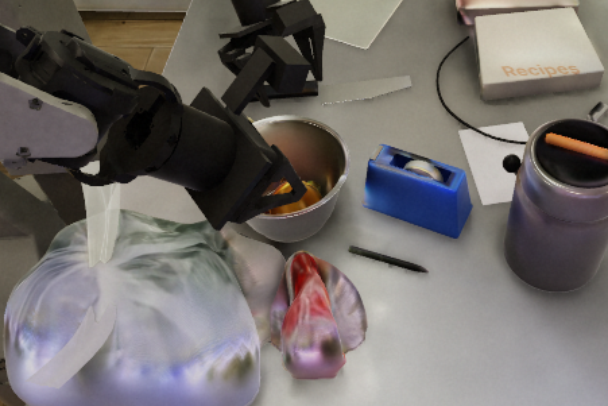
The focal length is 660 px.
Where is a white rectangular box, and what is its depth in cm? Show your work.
Pixel: (558, 37)
Opposite edges: (476, 59), (592, 46)
Apparent span = √((592 - 476)² + (59 - 46)²) = 117 px
Real span ≈ 20.1 cm
Distance = focal length · real span / apparent span = 660 · 20.1 / 117 = 113.4 cm
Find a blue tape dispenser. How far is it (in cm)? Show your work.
Pixel: (399, 182)
Opposite edges: (366, 171), (471, 208)
Apparent span = √((471 - 366)² + (208 - 171)²) = 111 px
Real span ≈ 15.7 cm
Distance = focal length · real span / apparent span = 660 · 15.7 / 111 = 93.4 cm
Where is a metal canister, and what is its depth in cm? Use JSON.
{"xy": [584, 181], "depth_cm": 71.1}
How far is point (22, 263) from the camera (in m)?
1.316
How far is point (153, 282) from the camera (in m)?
0.688
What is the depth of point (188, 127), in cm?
45.3
